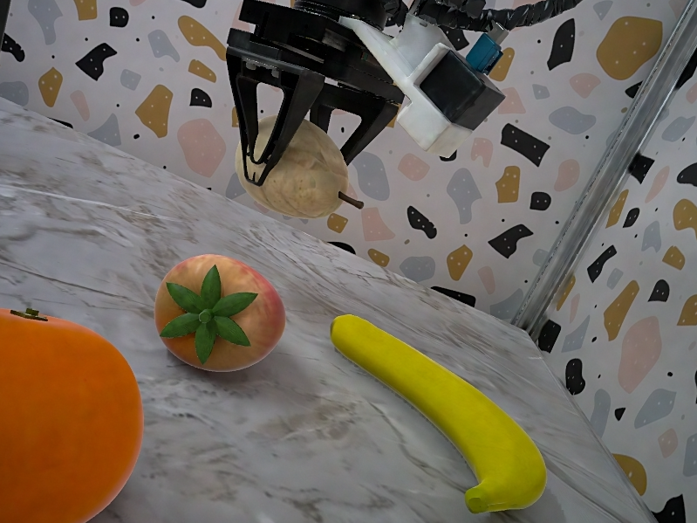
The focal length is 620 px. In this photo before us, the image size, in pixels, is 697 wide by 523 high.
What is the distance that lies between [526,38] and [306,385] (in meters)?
0.496

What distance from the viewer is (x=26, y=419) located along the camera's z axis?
0.425ft

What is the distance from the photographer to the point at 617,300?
561 millimetres

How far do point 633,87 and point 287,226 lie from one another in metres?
0.384

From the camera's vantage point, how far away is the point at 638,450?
0.441 m

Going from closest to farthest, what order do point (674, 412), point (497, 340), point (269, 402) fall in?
point (269, 402), point (674, 412), point (497, 340)

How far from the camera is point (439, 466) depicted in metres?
0.294

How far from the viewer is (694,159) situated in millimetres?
540

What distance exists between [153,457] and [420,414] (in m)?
0.170

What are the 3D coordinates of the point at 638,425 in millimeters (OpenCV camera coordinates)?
(209, 119, 454)

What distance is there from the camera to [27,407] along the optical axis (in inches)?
5.14

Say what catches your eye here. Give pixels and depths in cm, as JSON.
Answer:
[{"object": "red fruit", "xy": [237, 326], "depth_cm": 26.5}, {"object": "yellow banana", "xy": [478, 426], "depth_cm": 30.3}, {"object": "cream colored pear", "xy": [298, 192], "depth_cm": 37.2}]

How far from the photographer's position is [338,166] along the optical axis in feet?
1.257

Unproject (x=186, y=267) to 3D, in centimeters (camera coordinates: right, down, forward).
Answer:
(-7.2, 0.3, 27.1)

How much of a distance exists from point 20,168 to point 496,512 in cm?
38.6

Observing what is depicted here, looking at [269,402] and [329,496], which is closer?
[329,496]

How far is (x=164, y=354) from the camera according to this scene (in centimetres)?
28.1

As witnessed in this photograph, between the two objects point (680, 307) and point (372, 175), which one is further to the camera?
point (372, 175)
